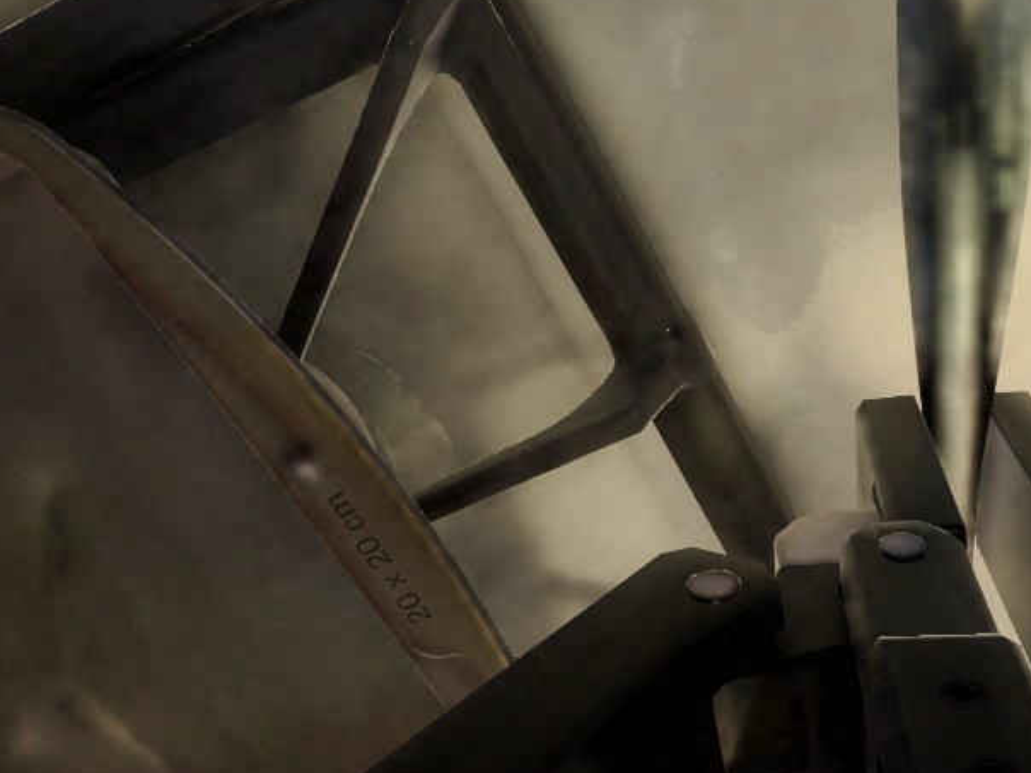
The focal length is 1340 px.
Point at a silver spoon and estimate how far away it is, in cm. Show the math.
Location: (944, 28)
Endpoints: (901, 189), (1027, 189)
Apparent size = 1027 − 901 = 126 px
Physical size ≈ 1.3 cm
Distance from the camera = focal length × physical size / apparent size = 1340 × 1.3 / 126 = 13.8 cm
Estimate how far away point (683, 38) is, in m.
0.294
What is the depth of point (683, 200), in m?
0.308
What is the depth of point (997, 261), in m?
0.149
